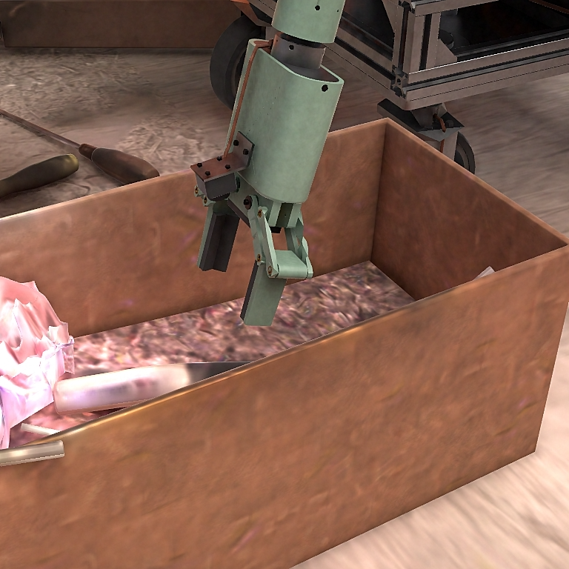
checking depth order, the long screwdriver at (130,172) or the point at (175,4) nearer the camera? the long screwdriver at (130,172)
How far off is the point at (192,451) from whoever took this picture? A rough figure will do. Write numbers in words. eighty centimetres
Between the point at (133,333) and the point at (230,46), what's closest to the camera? the point at (133,333)
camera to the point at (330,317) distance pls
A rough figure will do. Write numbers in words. one hundred eleven centimetres
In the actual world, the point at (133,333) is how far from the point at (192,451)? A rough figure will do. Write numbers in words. twenty-seven centimetres
